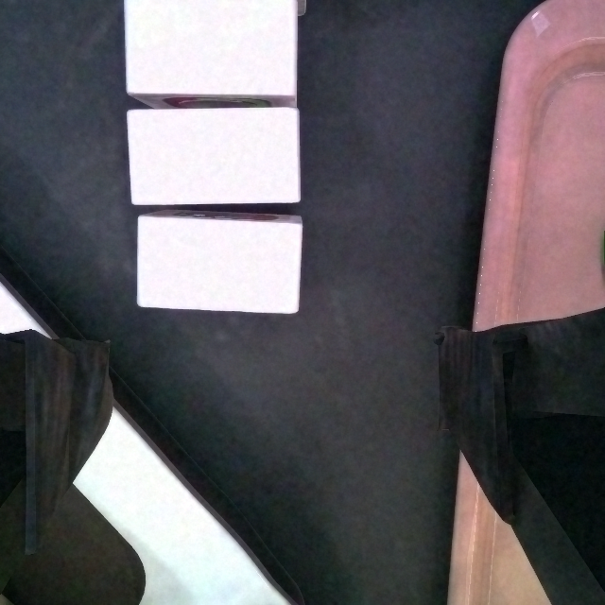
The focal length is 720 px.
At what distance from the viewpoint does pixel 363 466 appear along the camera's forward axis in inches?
8.22

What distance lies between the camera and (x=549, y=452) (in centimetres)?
8.3

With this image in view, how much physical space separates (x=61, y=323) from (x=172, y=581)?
0.228 feet

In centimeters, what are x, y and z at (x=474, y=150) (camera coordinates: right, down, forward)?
(4.6, -4.1, 19.4)

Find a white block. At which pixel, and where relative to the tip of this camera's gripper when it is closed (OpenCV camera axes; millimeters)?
(191, 145), offset (-20, -43, 46)

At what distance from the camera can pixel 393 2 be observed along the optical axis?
0.188 m

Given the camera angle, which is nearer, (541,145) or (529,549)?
(529,549)

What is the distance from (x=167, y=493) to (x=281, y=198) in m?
0.076

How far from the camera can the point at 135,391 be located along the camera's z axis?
205 millimetres

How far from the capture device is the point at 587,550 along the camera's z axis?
0.068m

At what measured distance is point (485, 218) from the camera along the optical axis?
18.4 cm

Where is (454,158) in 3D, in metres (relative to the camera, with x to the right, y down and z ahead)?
(0.041, -0.039, 0.194)

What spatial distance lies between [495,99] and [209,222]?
0.286 ft

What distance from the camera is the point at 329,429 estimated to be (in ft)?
0.679

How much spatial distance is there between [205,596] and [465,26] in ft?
0.521

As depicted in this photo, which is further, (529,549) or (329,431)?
(329,431)

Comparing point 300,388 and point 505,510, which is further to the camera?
point 300,388

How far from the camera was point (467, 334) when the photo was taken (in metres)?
0.094
